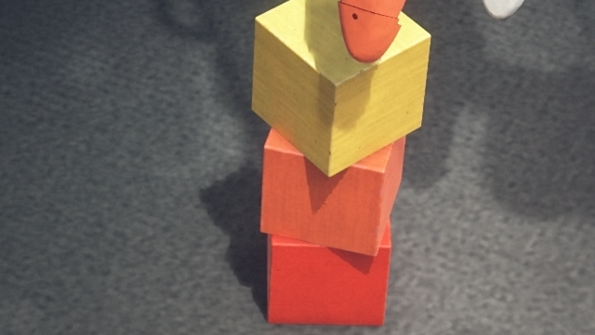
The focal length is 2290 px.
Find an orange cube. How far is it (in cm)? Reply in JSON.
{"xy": [351, 211], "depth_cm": 55.4}
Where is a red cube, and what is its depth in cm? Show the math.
Pixel: (296, 270)
Endpoints: (267, 271), (388, 271)
Apparent span = 388 - 267 = 121 px
Actual span ≈ 3.0 cm
Distance from the camera = focal length · actual span / apparent span = 2290 · 3.0 / 121 = 56.8 cm
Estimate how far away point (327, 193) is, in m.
0.552
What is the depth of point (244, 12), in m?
0.673
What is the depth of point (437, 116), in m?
0.644
